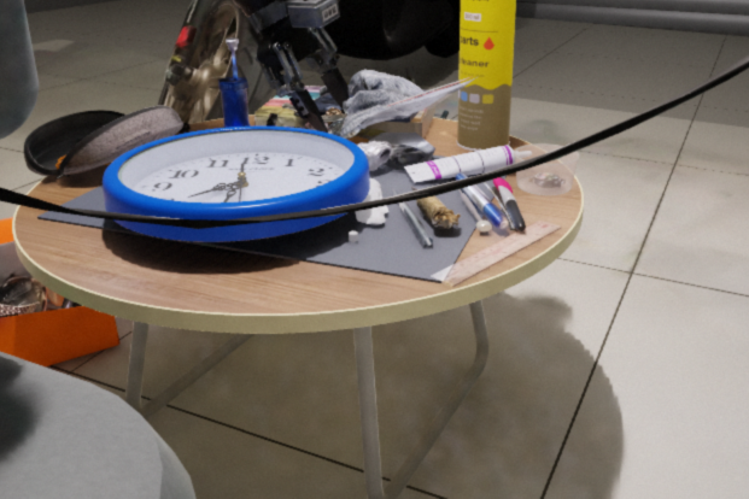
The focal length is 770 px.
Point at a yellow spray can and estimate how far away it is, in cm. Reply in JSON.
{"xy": [474, 122], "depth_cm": 91.8}
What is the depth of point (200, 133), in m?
0.811
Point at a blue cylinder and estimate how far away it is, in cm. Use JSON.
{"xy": [232, 97], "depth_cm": 97.7}
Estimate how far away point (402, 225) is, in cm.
71.6
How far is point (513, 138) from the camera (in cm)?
98.3
